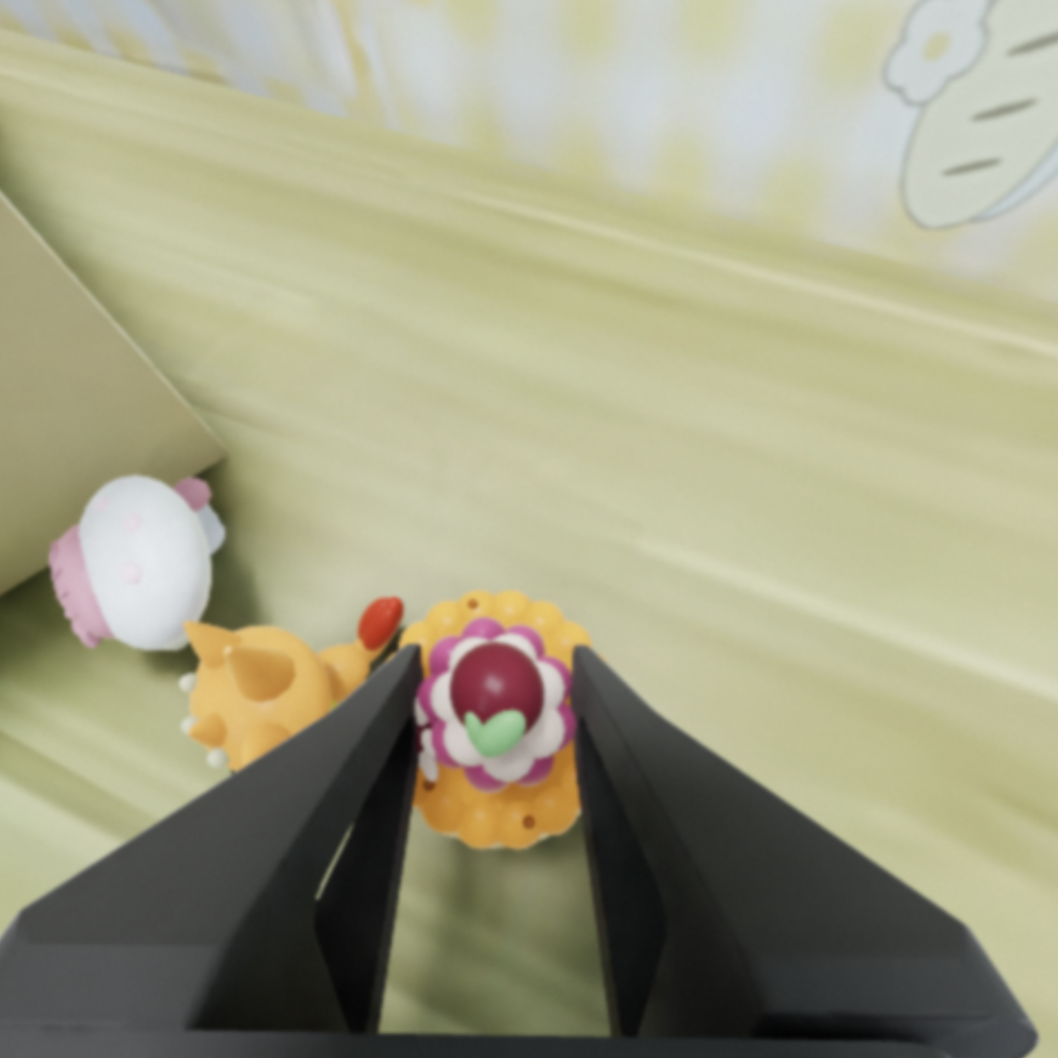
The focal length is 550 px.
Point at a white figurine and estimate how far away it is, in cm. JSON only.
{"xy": [152, 537], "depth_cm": 13.5}
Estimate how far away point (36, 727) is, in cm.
16.5
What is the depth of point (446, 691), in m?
0.097
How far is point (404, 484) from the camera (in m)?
0.191
